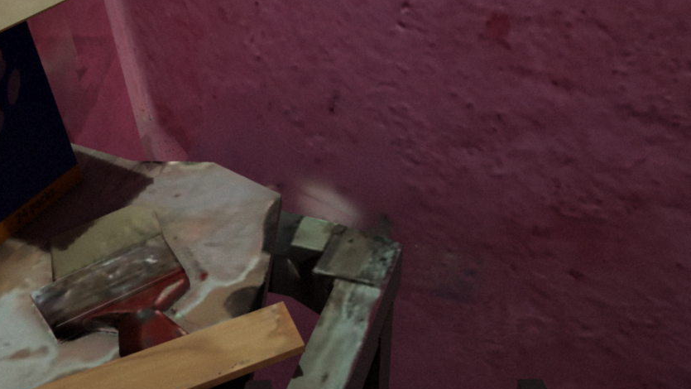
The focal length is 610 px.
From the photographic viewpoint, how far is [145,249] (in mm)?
420

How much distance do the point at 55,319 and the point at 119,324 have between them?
0.039m

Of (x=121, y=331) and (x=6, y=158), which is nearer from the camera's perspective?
(x=121, y=331)

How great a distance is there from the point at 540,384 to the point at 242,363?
201 millimetres

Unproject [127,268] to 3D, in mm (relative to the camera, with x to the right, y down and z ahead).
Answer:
(-146, 50, 405)

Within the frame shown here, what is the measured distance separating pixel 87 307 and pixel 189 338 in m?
0.078

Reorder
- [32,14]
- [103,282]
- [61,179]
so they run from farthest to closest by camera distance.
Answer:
[61,179], [103,282], [32,14]

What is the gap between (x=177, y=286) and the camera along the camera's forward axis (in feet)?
1.300

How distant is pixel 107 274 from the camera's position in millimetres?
401

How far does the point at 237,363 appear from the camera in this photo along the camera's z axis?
33.3 cm

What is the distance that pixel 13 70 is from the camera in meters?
0.426

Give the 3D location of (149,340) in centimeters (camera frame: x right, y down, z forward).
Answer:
(-11.6, 8.7, 35.8)

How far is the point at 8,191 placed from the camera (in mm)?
443

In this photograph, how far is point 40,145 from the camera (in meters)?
0.462

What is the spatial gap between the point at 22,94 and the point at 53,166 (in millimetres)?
64

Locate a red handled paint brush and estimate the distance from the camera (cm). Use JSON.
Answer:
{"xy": [93, 261], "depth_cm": 41.5}

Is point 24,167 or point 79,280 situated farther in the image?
point 24,167

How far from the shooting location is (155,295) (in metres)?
0.388
